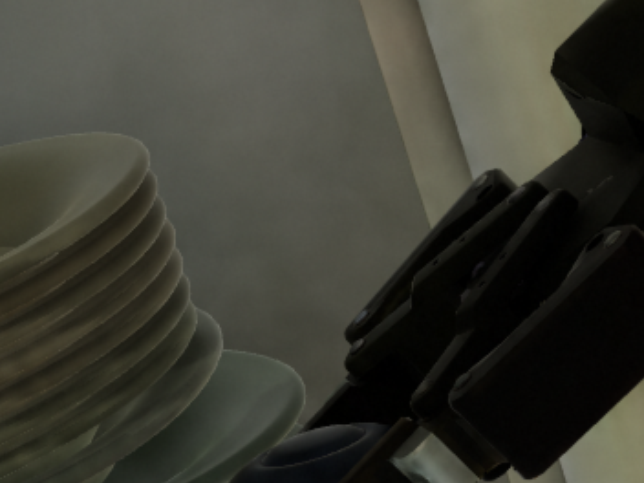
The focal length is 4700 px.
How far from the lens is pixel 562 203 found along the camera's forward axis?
1.116 metres

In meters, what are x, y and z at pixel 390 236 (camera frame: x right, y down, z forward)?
(0.020, -0.001, 1.390)

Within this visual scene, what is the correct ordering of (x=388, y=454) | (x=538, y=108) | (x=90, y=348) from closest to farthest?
(x=388, y=454) < (x=90, y=348) < (x=538, y=108)

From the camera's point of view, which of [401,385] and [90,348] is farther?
[90,348]

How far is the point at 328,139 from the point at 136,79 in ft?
0.211

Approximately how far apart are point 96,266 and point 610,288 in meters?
0.225

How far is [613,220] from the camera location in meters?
1.096

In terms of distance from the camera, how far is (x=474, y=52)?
1324 millimetres

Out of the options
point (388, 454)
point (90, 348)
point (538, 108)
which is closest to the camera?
point (388, 454)

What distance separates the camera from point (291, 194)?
1400 millimetres

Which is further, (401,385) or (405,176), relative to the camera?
(405,176)

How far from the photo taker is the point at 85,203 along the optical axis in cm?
125.9

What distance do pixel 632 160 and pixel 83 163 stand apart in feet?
0.816

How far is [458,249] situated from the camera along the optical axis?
1.147 metres

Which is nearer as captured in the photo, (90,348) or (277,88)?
(90,348)

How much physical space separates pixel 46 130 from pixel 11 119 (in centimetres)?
1.2

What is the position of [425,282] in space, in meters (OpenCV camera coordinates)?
(0.025, 0.010, 1.150)

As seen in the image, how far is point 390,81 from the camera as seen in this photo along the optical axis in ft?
4.434

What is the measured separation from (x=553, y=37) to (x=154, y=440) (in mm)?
165

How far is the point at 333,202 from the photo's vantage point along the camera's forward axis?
1.395 metres

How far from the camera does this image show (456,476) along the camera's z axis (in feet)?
3.566

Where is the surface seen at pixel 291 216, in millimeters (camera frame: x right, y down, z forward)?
(-9, -7, 1402)

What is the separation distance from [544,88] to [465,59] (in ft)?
0.078
